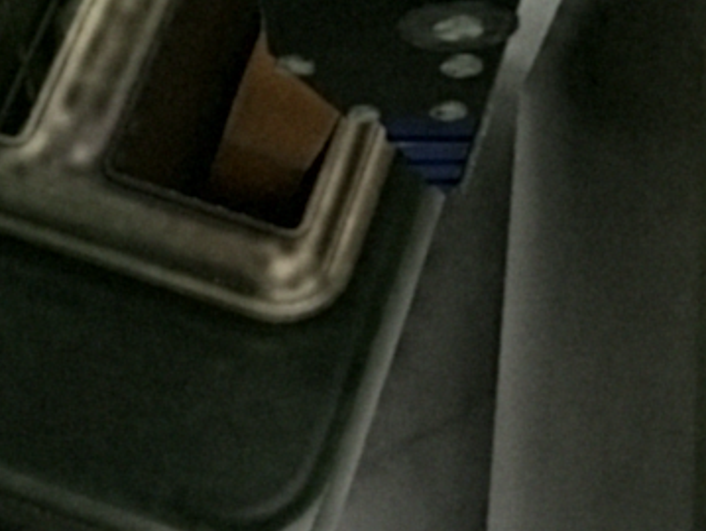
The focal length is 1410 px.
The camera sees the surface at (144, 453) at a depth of 23.1 centimeters.
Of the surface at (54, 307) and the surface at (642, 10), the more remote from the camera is the surface at (642, 10).
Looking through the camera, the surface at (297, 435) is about 23.4 centimeters away.
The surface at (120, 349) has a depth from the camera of 23.7 centimeters.
